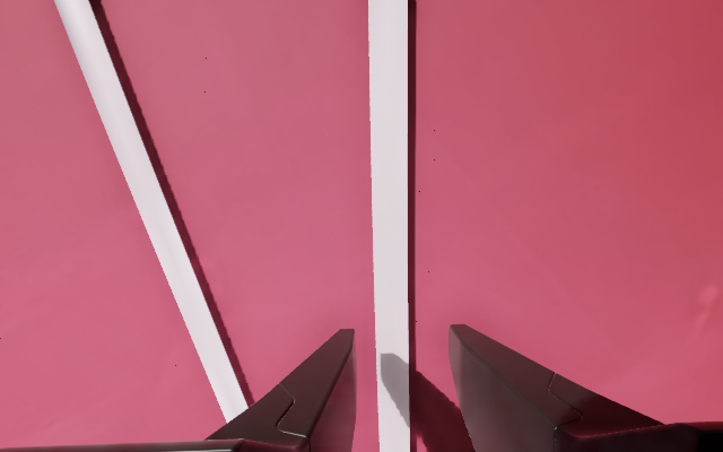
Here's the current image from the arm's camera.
Query: Quick check: how far is the white strip near (383, 24) from the surface at (319, 307)?
Result: Best guess: 7.8 centimetres.
Query: Quick check: how far is the surface at (66, 118) from the surface at (223, 371)?
Result: Best guess: 8.1 centimetres.
Query: Quick check: how far is the surface at (452, 135) from the surface at (272, 105)?
Result: Best guess: 4.8 centimetres.
